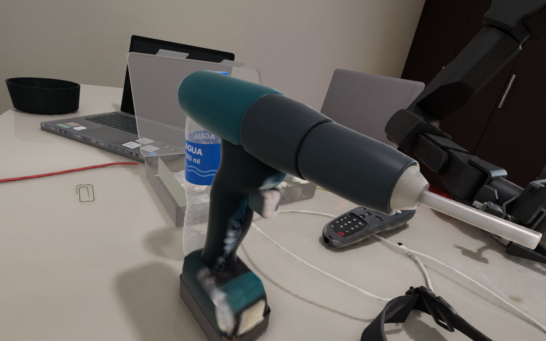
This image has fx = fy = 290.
<question>What is the Euclidean distance between the black bowl at pixel column 65, row 99 and the red cable at pixel column 115, row 163 (inches)?</question>
<answer>14.6</answer>
<question>In this picture, how far from the camera is the spot at pixel column 405, row 205 (inches)?</question>
<answer>4.9</answer>
<question>Where along the depth axis is the black strap at pixel column 441, row 307, counting from the camera (inches)?</question>
<answer>10.6</answer>
<question>Determine whether the red cable at pixel column 115, row 163 or the white cable at pixel column 410, row 255 is closer to the camera.</question>
<answer>white cable</answer>
<question>The black bowl at pixel column 65, row 99 further away than the teal cordless drill at pixel column 262, row 151?</question>
<answer>Yes</answer>
